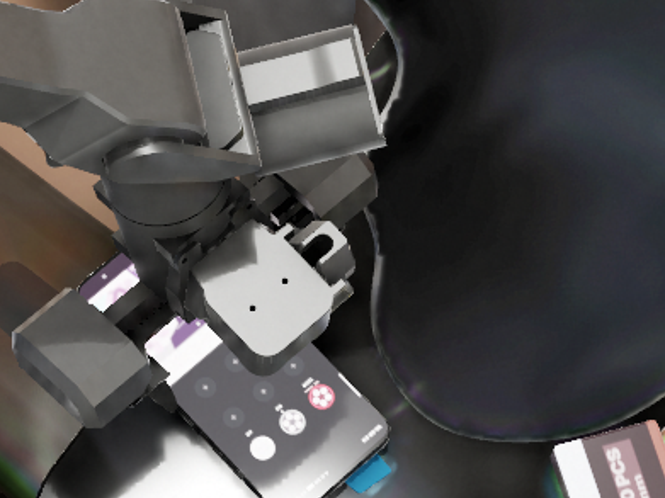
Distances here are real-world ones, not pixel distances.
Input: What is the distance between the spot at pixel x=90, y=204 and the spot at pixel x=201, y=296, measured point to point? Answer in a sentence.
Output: In the real scene, the spot at pixel x=90, y=204 and the spot at pixel x=201, y=296 are separated by 0.85 m, point to point.
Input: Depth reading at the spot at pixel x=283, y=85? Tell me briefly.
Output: The depth of the spot at pixel x=283, y=85 is 1.47 m.
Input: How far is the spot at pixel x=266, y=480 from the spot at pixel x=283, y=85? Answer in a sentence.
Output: A string stretched from the spot at pixel x=266, y=480 to the spot at pixel x=283, y=85 would measure 0.25 m.
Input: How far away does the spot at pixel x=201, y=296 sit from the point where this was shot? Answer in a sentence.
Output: The spot at pixel x=201, y=296 appears at a camera distance of 1.53 m.
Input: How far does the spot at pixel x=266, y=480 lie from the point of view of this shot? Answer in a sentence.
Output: The camera is separated from the spot at pixel x=266, y=480 by 1.64 m.
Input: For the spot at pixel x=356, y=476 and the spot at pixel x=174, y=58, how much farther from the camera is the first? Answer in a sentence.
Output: Seen from the camera, the spot at pixel x=356, y=476 lies further off than the spot at pixel x=174, y=58 by about 0.22 m.
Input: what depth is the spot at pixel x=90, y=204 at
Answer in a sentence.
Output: Along the camera's viewing axis, the spot at pixel x=90, y=204 is 2.37 m out.
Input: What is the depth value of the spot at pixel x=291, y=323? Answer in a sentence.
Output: The estimated depth of the spot at pixel x=291, y=323 from the camera is 1.53 m.
